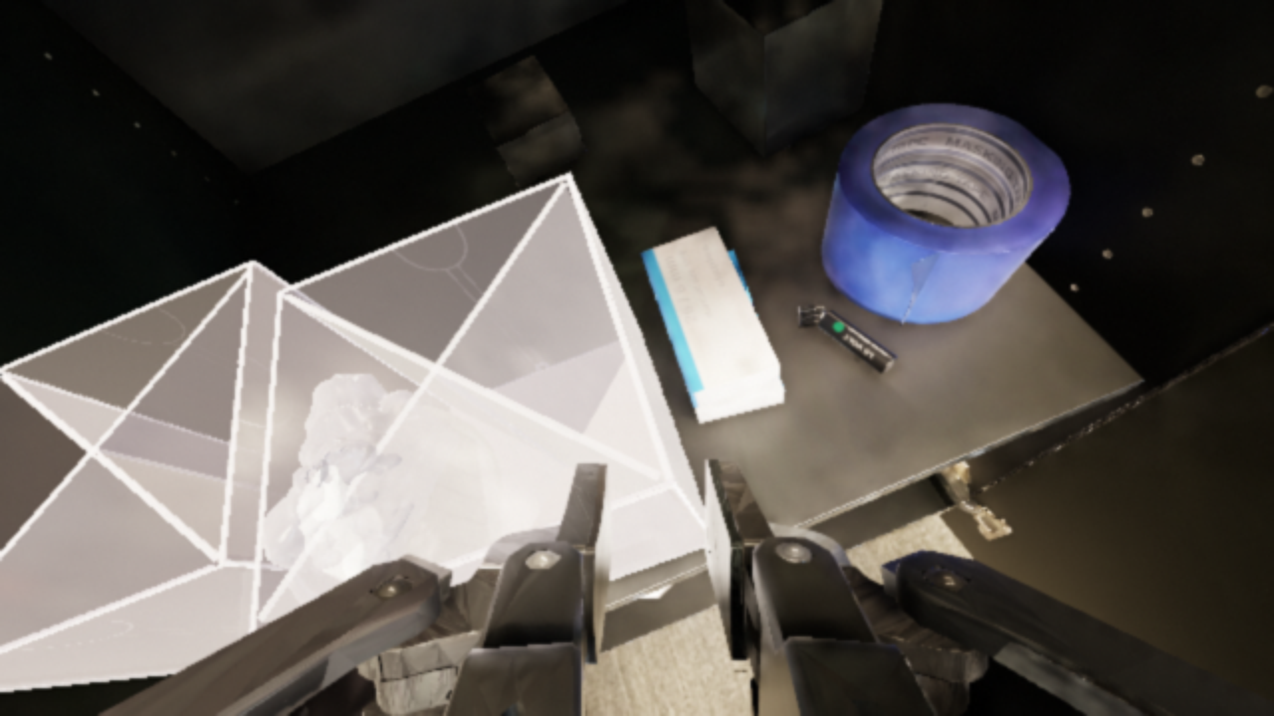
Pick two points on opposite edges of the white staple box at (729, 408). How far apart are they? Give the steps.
Physical size: about 5.5 cm
Edges: (698, 420), (784, 388)
Size in pixels = sqrt((784 - 698)^2 + (420 - 388)^2) = 92 px
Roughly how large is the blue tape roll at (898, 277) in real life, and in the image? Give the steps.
Physical size: about 11.8 cm
Edges: (852, 135), (1008, 278)
Size in pixels = sqrt((1008 - 852)^2 + (278 - 135)^2) = 212 px
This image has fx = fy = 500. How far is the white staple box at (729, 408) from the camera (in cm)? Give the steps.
Depth = focal length * physical size / size in pixels = 500 * 5.5 / 92 = 29.9 cm
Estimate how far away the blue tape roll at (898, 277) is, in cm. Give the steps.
Depth = focal length * physical size / size in pixels = 500 * 11.8 / 212 = 27.8 cm
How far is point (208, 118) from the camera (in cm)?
51.6
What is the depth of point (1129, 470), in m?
0.312
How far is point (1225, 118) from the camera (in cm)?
19.9
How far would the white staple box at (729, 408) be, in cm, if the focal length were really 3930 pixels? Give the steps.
Depth = focal length * physical size / size in pixels = 3930 * 5.5 / 92 = 234.9 cm
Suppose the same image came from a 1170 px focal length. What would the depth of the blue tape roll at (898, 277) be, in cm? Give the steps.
Depth = focal length * physical size / size in pixels = 1170 * 11.8 / 212 = 65.1 cm
